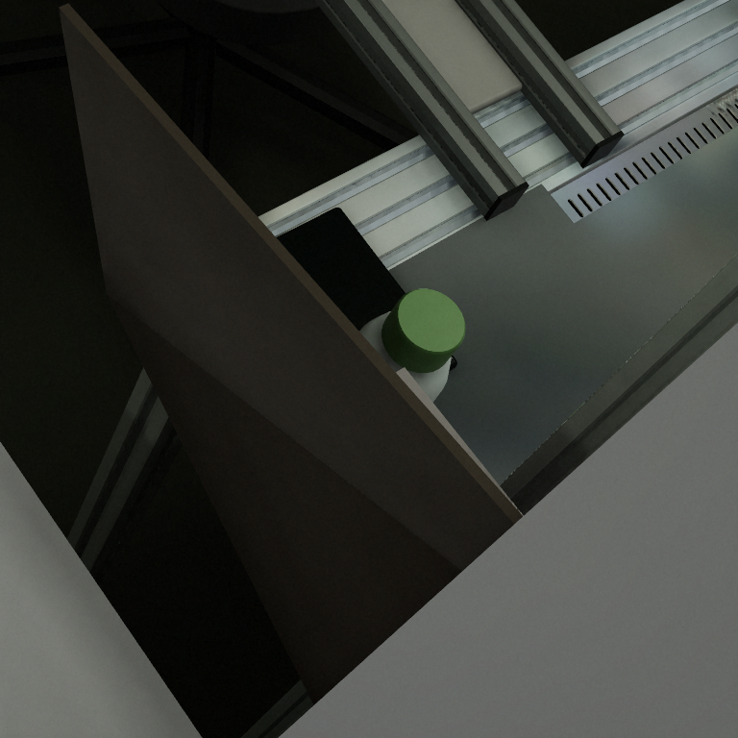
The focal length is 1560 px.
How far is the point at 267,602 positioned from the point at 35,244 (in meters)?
1.020

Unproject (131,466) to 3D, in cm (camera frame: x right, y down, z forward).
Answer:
(-19.1, 7.8, 125.0)

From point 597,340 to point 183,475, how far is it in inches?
31.46

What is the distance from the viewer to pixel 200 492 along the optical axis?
6.020 feet

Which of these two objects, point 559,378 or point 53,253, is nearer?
point 559,378

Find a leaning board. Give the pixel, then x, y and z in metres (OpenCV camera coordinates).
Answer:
(256, 399), at (-0.064, 0.017, 0.878)

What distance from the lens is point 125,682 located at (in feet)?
3.094

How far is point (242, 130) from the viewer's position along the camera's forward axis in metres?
2.091

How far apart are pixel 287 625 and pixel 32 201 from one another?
1090mm

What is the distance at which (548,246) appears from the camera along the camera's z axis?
3.870 feet

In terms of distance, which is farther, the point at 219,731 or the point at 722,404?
the point at 219,731

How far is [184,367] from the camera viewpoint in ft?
3.230

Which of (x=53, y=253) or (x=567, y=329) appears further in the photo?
(x=53, y=253)

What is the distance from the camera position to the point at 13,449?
5.854 feet

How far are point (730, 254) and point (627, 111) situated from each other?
0.474ft

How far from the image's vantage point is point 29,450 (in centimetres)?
179.0

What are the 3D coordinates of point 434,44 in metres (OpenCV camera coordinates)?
(0.051, -0.253, 1.219)

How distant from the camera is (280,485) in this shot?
90.6cm
